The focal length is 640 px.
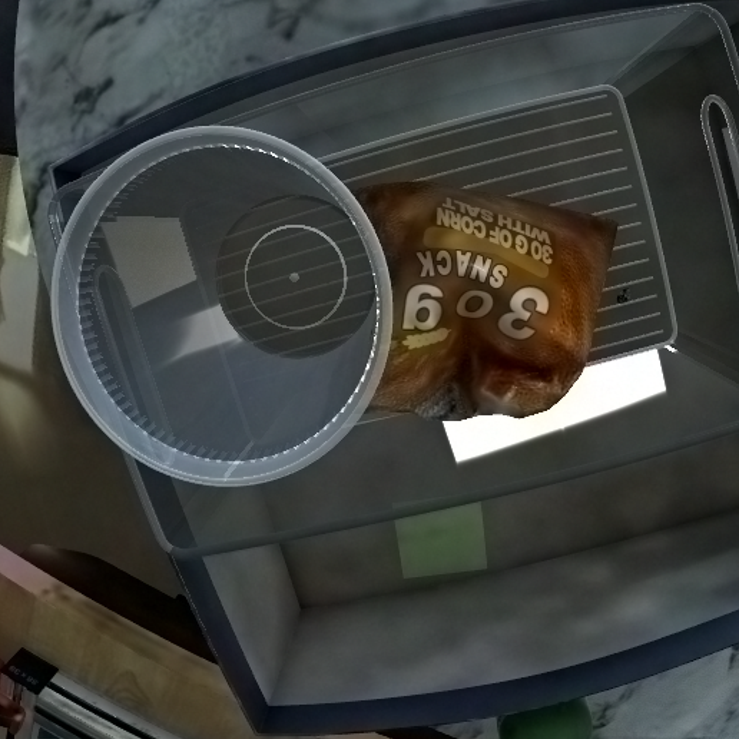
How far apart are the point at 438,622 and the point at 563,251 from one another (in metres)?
0.20

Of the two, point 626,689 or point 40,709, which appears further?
point 40,709

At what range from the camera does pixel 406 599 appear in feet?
1.19

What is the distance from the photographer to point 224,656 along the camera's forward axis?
0.865 feet

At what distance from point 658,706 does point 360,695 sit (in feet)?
0.79

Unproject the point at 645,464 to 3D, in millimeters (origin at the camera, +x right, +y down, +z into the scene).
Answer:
(157, 54, 340)

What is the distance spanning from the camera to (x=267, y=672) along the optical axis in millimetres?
301

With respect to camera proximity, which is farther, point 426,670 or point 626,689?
point 626,689

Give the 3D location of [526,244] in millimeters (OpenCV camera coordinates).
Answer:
(64, -51, 253)

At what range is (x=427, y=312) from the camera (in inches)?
9.25

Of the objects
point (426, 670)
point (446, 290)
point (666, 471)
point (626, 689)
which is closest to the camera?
point (446, 290)

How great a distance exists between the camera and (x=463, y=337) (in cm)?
27.5

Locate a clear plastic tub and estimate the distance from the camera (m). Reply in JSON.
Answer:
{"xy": [149, 278], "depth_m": 0.259}

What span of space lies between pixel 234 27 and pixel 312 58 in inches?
5.48

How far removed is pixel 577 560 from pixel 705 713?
19.1 cm

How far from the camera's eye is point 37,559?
48.7 cm

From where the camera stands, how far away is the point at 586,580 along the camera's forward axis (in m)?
0.33

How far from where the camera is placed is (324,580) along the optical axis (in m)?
0.37
